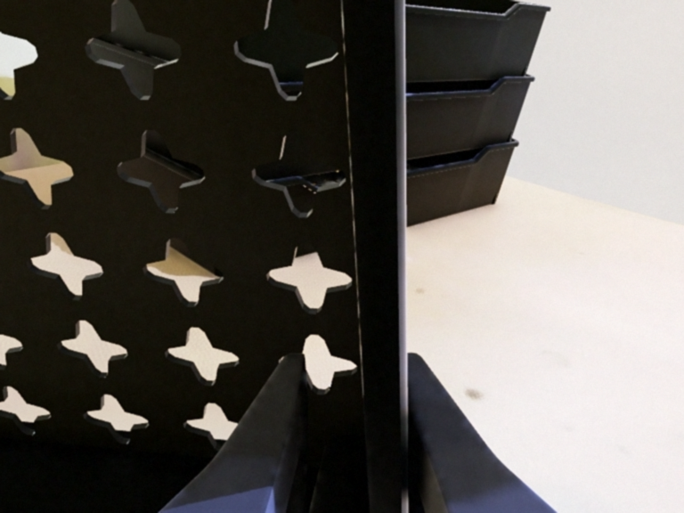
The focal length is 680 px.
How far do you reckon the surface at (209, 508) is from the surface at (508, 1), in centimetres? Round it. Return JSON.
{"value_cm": 58}
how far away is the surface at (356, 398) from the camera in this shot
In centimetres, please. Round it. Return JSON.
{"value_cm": 15}
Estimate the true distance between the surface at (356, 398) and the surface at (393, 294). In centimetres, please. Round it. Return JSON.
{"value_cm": 9}
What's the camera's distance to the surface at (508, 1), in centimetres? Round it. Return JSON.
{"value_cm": 57}
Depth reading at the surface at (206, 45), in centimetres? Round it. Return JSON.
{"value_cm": 11}
